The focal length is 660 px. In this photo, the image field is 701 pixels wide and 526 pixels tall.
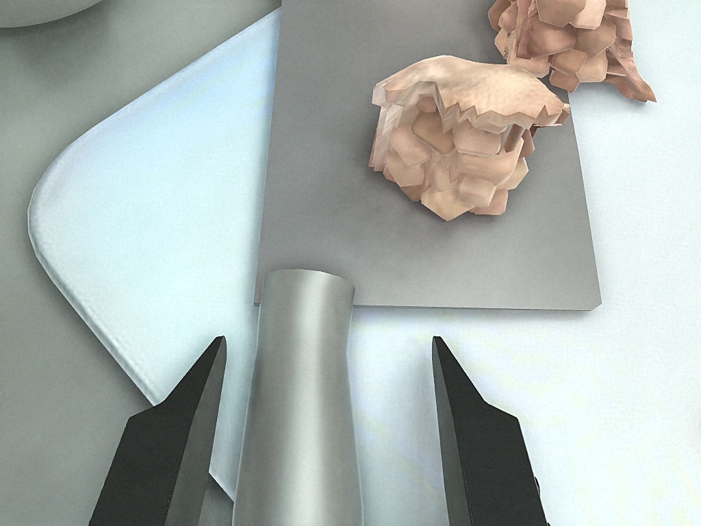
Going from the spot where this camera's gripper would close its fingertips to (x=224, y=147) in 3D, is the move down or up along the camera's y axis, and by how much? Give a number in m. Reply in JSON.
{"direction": "up", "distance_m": 0.052}

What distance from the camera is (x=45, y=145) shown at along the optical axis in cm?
21.0

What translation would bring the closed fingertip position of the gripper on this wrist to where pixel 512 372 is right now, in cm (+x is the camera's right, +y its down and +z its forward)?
(4.6, 1.0, 0.6)

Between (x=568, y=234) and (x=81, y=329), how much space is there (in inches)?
5.35

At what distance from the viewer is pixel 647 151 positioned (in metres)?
0.197

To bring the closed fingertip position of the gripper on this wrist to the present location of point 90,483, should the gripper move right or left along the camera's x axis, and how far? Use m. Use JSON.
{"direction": "left", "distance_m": 0.059}

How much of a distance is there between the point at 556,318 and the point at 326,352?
0.207ft

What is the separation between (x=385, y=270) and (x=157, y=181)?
73mm

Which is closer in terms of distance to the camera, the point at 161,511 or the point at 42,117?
the point at 161,511

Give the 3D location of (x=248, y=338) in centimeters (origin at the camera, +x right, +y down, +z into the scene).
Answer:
(-2.6, 1.9, 16.9)

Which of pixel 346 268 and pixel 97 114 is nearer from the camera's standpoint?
pixel 346 268

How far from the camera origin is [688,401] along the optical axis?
0.532ft

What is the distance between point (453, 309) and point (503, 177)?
36 millimetres

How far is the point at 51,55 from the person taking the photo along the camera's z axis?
22.8cm

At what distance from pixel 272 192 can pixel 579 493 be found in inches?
4.21

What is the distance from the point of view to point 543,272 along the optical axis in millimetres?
173

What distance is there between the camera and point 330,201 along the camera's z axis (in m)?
0.178

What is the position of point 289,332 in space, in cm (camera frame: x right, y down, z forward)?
(-1.4, 1.6, 15.3)

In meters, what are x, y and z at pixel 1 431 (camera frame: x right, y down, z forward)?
(-0.089, 0.043, 0.168)

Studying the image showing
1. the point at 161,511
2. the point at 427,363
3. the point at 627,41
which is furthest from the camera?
the point at 627,41

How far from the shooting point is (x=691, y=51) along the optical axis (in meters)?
0.216

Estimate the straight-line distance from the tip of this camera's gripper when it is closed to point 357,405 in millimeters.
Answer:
18

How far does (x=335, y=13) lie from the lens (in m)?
0.213

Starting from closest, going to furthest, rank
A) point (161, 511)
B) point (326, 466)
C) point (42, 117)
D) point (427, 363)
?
1. point (161, 511)
2. point (326, 466)
3. point (427, 363)
4. point (42, 117)

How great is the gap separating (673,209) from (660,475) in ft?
0.249

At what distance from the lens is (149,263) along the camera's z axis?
7.04 inches

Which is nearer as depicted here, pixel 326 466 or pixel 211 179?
pixel 326 466
